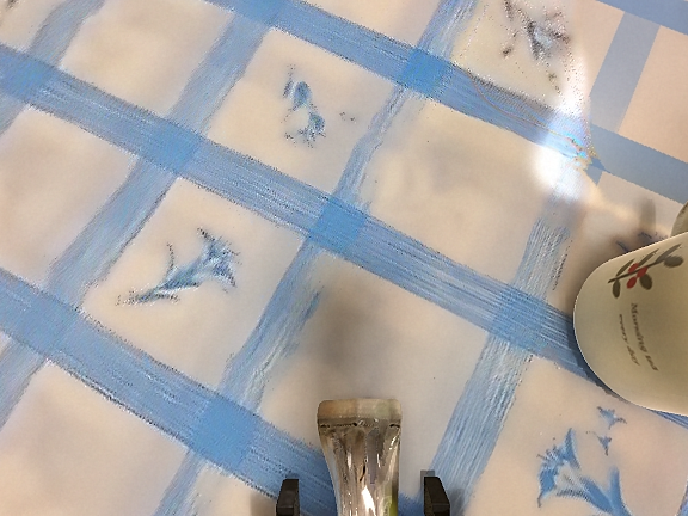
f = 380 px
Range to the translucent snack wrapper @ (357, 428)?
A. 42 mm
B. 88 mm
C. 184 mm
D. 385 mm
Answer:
C
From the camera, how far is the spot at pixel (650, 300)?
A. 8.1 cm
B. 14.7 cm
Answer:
B
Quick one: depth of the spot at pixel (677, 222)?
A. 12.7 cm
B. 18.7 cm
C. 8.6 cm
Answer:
B
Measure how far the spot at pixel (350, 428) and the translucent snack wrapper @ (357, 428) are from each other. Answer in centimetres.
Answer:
0.3 cm
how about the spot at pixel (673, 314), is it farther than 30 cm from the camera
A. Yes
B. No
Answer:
B
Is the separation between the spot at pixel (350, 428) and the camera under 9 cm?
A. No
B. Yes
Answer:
A
